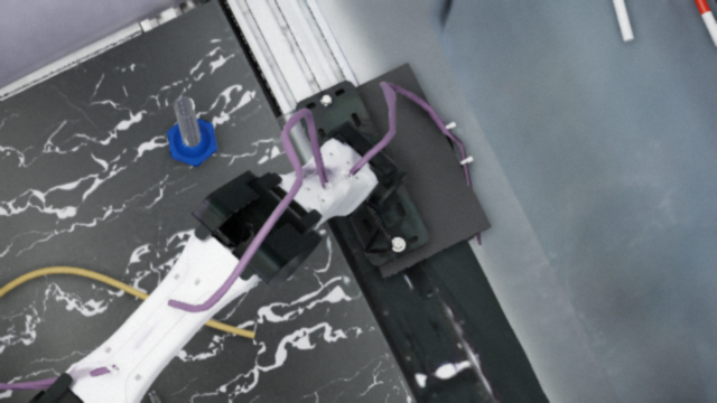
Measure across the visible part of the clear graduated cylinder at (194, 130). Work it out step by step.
Real size ≈ 5.2 cm
Edges: (167, 136), (213, 127)
Size in the image = √((213 − 167)² + (136 − 127)²) = 47 px
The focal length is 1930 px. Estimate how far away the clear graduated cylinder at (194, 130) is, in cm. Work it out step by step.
Depth = focal length × real size / size in the image = 1930 × 5.2 / 47 = 213.5 cm
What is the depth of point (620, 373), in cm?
206.3
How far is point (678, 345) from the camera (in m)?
2.07
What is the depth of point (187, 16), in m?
2.12
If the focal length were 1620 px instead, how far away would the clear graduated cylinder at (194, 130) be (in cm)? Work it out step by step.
Depth = focal length × real size / size in the image = 1620 × 5.2 / 47 = 179.2 cm
